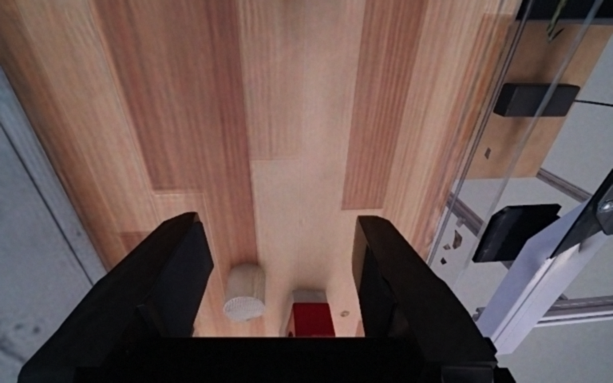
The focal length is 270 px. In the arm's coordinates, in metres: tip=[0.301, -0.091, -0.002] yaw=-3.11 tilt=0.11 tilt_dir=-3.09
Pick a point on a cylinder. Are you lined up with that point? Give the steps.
Cylinder: pixel (248, 294)
Spot straight below the gripper: (277, 152)
Gap right in the image ≈ -0.025 m
Gap up in the image ≈ -0.089 m
Image right, in the arm's axes = (cos(yaw), sin(yaw)) = (cos(-3.11), sin(-3.11)) = (-1.000, -0.032)
Image up, in the arm's axes = (-sin(yaw), cos(yaw)) = (0.032, -1.000)
Move = gap right * image right + gap up * image up = -0.025 * (-1.000, -0.032) + (-0.089) * (0.032, -1.000) = (0.022, 0.090) m
Goal = tip + move = (0.301, -0.091) + (0.022, 0.090) = (0.323, -0.001) m
Distance to move = sqrt(0.022^2 + 0.090^2) = 0.093 m
Lined up (within 0.02 m)? 0.093 >= 0.02, so no
